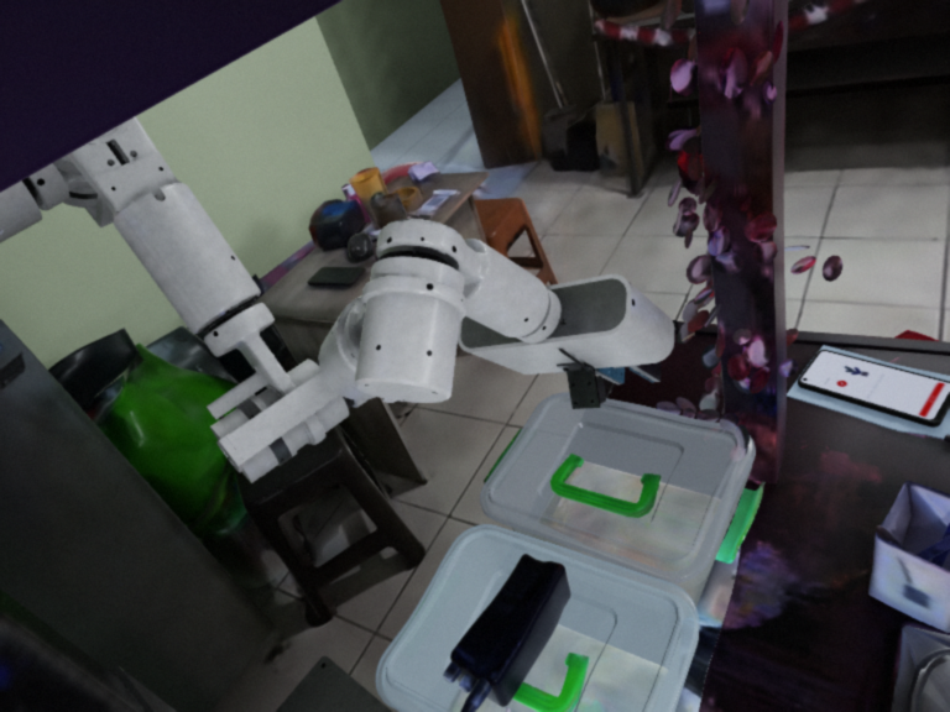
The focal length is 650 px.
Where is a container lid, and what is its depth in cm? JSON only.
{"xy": [671, 530], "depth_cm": 59.8}
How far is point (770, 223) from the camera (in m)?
0.537
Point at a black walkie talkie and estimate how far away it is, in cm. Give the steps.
Position in the image: (523, 633)
Edge pixels: (477, 619), (540, 653)
Apparent size = sqrt((540 - 477)^2 + (653 - 619)^2) = 72 px
True size: about 5.9 cm
Distance from the camera = focal length * true size / apparent size = 650 * 5.9 / 72 = 53.3 cm
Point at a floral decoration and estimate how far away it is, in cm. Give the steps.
Position in the image: (718, 247)
Edge pixels: (707, 209), (733, 273)
Apparent size = sqrt((733 - 707)^2 + (273 - 209)^2) = 69 px
True size: about 5.9 cm
Distance from the camera = focal length * true size / apparent size = 650 * 5.9 / 69 = 55.6 cm
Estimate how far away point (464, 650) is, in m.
0.528
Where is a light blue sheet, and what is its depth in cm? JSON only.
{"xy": [901, 423], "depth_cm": 76.2}
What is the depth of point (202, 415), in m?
1.792
